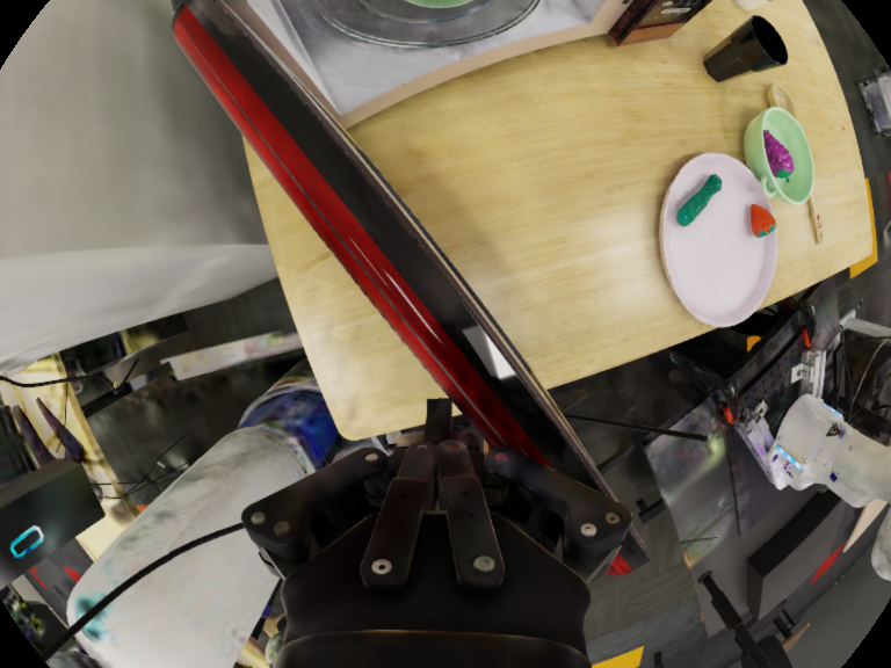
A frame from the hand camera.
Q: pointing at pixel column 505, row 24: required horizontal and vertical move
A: Right by 0.066 metres, up by 0.315 metres
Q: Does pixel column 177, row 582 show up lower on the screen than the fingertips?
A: Yes
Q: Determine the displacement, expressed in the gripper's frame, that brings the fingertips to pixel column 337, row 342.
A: Left by 0.131 metres, down by 0.053 metres, forward by 0.246 metres
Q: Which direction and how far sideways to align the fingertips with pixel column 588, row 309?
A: Right by 0.181 metres
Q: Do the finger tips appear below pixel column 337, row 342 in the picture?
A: Yes
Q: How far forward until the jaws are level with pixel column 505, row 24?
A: 0.210 metres
